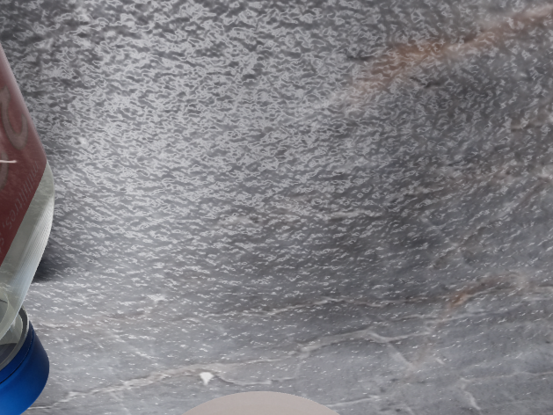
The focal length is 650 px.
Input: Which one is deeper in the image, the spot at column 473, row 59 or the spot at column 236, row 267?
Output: The spot at column 236, row 267.
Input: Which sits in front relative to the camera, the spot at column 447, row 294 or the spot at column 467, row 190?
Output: The spot at column 467, row 190.
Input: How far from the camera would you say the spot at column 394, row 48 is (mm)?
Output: 148 millimeters.
